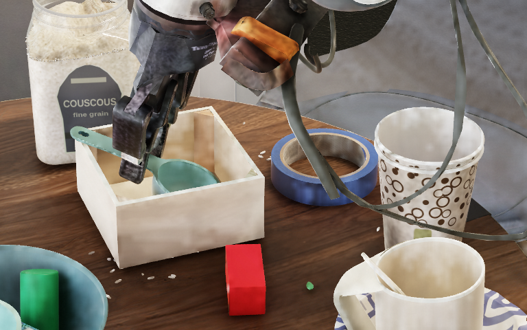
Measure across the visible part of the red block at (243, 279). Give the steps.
Actual span ~ 3.1 cm
Edge pixels: (226, 280), (264, 278)
Span in the image = sqrt((264 - 226)**2 + (280 - 278)**2) = 38 px
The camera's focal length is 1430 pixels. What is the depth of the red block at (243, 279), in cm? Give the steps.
Depth = focal length * actual span / span in the image = 1430 * 3.1 / 38 = 116.7 cm
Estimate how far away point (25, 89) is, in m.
2.544
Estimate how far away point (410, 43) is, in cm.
289.7
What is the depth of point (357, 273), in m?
1.055
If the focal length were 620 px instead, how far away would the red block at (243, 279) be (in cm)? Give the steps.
Depth = focal length * actual span / span in the image = 620 * 3.1 / 38 = 50.6 cm
